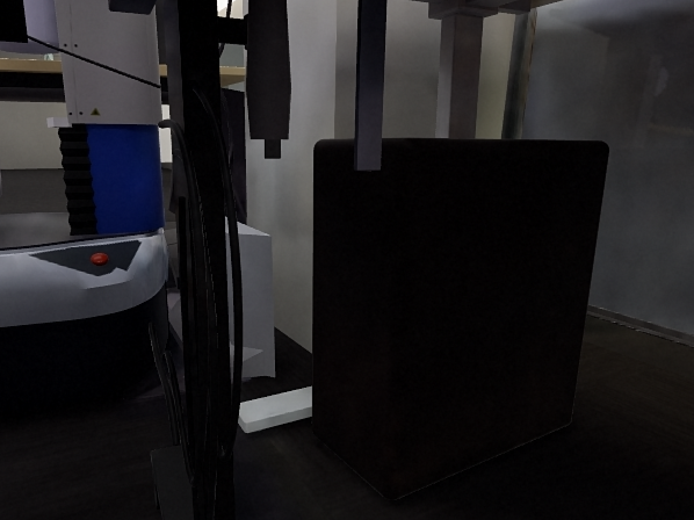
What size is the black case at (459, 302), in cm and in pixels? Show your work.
Real size ≈ 52.5 cm
Edges: (457, 473), (461, 138)
Size in the image = √((461 − 457)² + (473 − 138)²) = 335 px
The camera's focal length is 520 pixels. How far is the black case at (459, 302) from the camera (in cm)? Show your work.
Depth = focal length × real size ÷ size in the image = 520 × 52.5 ÷ 335 = 81.5 cm
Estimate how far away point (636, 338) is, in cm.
148.9
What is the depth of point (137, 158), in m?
1.094
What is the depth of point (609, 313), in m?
1.085
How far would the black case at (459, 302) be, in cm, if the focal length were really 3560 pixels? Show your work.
Depth = focal length × real size ÷ size in the image = 3560 × 52.5 ÷ 335 = 557.9 cm
